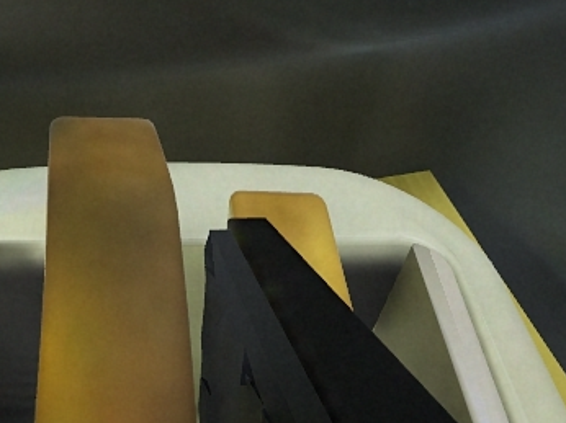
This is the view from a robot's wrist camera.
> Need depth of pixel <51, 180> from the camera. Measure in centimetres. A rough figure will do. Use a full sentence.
Measured from the camera, pixel <51, 180> is 9 centimeters away.
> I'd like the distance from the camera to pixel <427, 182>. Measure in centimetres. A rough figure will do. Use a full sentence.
From the lens, pixel <427, 182> is about 42 centimeters away.
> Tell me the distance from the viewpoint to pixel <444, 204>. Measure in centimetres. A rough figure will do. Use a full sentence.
In this image, the depth of pixel <444, 204> is roughly 41 centimeters.
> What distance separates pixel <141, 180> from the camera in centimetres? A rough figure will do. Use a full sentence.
Seen from the camera, pixel <141, 180> lies at a depth of 9 centimeters.
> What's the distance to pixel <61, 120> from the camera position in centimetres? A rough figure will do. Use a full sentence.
The distance from the camera to pixel <61, 120> is 10 centimeters.
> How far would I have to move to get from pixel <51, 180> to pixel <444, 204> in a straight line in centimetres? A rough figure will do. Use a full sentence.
The distance separating pixel <51, 180> and pixel <444, 204> is roughly 34 centimeters.
